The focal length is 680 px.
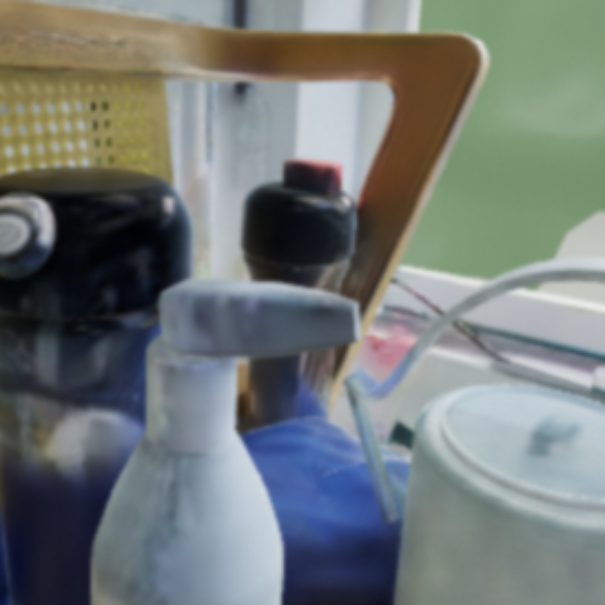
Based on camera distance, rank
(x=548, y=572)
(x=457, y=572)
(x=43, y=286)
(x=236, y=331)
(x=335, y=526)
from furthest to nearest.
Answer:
(x=335, y=526) → (x=457, y=572) → (x=548, y=572) → (x=43, y=286) → (x=236, y=331)

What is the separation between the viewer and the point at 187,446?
0.713 ft

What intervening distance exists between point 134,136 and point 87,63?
0.223 feet

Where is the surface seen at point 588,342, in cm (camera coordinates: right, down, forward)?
(38.5, 5.0, 96.3)

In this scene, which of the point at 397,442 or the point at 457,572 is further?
the point at 397,442

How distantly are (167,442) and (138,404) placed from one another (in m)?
0.083

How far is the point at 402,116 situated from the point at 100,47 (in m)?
0.230

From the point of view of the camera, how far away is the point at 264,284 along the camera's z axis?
208 millimetres

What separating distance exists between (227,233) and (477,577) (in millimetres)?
691

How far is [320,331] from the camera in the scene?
0.654ft

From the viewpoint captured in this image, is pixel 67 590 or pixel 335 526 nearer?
pixel 67 590

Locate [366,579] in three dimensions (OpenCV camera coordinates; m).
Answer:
(0.034, 0.148, 0.391)

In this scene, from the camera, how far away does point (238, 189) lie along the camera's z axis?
0.939 metres

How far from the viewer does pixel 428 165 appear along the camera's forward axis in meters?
0.519

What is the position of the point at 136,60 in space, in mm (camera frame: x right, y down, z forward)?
(-122, -178, 479)

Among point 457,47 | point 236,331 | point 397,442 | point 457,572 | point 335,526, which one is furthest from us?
point 397,442

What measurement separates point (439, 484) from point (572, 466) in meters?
0.057

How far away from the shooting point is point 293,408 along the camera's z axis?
534 mm

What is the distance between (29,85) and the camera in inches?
15.99

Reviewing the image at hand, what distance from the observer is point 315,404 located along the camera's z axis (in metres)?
0.541

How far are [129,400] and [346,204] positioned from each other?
254mm

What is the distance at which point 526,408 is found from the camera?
358 mm

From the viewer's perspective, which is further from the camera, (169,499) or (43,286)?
(43,286)
